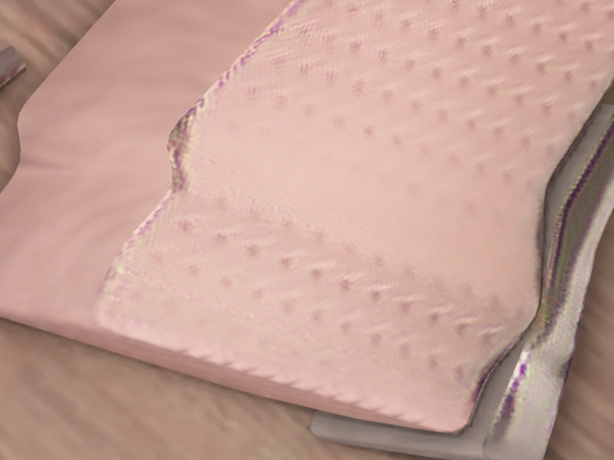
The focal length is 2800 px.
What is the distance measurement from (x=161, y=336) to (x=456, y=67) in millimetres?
83

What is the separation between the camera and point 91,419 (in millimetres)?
590

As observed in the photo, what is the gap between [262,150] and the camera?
0.57 meters

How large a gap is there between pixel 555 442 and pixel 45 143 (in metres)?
0.13

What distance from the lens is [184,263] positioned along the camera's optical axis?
56.3 centimetres

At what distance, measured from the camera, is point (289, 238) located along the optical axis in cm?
56.5

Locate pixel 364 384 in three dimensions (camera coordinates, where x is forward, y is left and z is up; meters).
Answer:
(0.557, -0.011, -0.031)

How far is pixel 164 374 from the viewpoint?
59.3cm

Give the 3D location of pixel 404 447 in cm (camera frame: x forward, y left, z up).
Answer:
(56.8, -2.0, -4.4)

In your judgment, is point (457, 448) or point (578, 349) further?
point (578, 349)

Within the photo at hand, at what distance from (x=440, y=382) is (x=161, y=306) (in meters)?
0.06

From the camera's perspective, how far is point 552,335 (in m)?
0.56

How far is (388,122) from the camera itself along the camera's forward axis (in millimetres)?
572

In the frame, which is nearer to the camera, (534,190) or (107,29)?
(534,190)

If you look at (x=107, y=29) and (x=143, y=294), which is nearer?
(x=143, y=294)

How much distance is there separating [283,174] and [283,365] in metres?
0.04

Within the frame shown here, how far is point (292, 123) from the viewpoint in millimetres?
572
